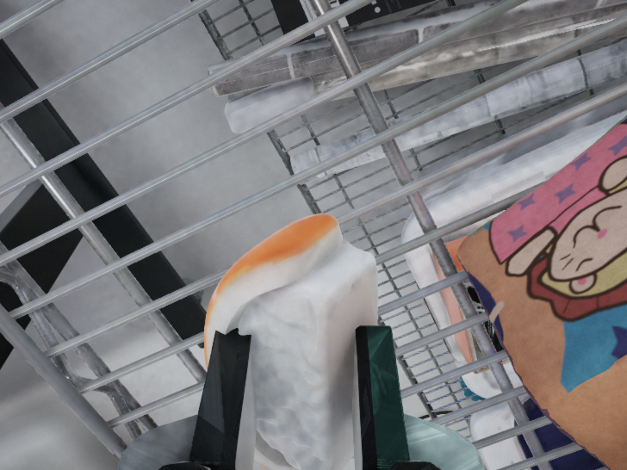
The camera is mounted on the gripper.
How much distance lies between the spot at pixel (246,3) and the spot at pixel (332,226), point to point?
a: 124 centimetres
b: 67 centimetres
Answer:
b: 67 centimetres
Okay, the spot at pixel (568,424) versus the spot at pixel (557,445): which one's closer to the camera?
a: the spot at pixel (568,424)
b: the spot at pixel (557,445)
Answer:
a: the spot at pixel (568,424)
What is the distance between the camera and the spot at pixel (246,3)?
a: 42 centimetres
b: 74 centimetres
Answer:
b: 74 centimetres
